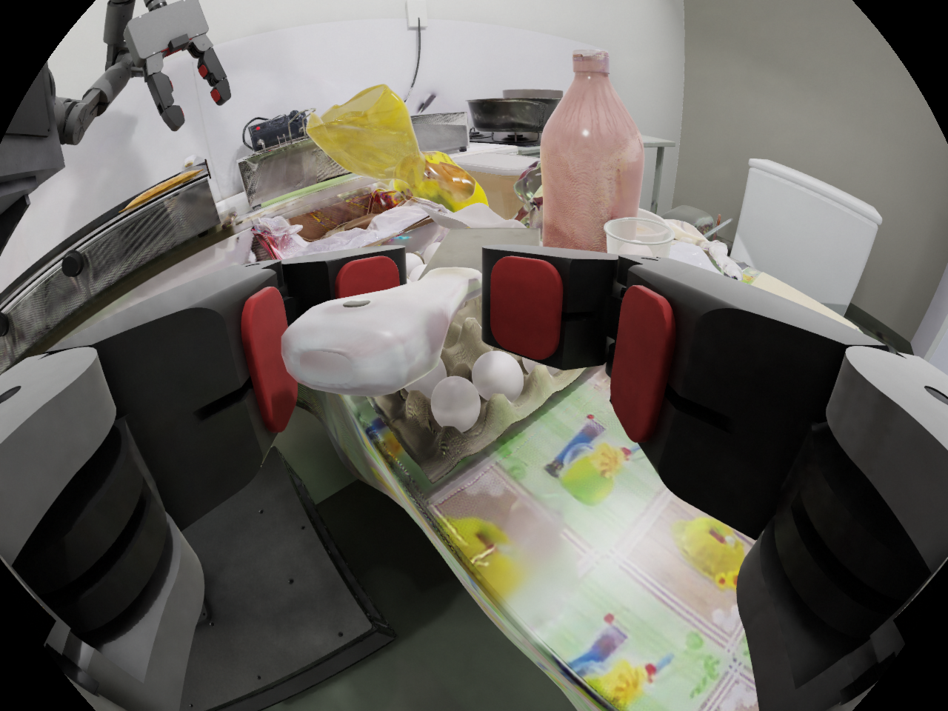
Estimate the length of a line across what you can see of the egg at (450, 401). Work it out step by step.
Real span ≈ 3.9 cm
Edges: (431, 396), (479, 409)
Span in pixels = √((479 − 431)² + (409 − 396)²) = 50 px
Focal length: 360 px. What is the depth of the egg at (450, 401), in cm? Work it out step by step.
Distance = focal length × real span / span in pixels = 360 × 3.9 / 50 = 28.1 cm
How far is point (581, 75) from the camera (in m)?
0.310
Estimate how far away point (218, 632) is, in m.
0.415
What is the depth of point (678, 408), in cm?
6.1
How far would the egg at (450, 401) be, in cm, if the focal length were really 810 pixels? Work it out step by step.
Distance = focal length × real span / span in pixels = 810 × 3.9 / 50 = 63.2 cm
